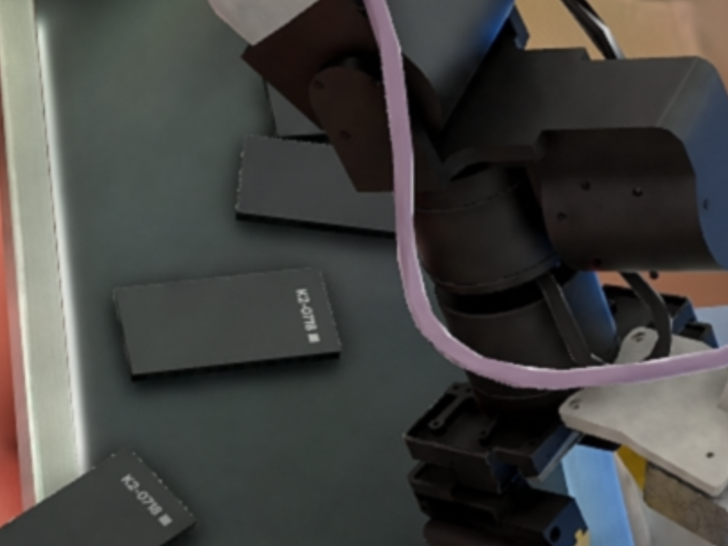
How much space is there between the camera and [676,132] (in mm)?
884

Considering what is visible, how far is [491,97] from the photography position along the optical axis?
0.932m

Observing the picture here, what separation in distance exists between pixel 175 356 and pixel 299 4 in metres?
0.277

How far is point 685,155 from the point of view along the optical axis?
2.911 feet

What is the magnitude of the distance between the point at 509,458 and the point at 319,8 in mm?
188

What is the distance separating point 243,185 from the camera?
1189 millimetres

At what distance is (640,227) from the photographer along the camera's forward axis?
2.975 feet

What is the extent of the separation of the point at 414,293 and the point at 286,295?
0.313 m

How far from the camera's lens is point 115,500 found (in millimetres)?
1085

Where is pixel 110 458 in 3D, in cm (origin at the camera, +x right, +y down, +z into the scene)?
(-10.1, 7.4, 109.6)

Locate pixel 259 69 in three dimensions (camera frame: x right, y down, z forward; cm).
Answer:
(-3.5, -6.9, 92.0)

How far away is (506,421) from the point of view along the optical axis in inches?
39.09

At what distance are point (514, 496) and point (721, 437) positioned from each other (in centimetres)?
8.2

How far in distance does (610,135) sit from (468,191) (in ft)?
0.208

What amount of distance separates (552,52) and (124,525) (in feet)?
0.901

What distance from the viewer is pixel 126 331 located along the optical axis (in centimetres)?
113.5

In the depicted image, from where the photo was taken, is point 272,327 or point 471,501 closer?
point 471,501

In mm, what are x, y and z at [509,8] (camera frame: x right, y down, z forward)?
(50, -91, 938)

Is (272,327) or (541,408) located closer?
(541,408)

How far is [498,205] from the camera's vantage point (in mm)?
941
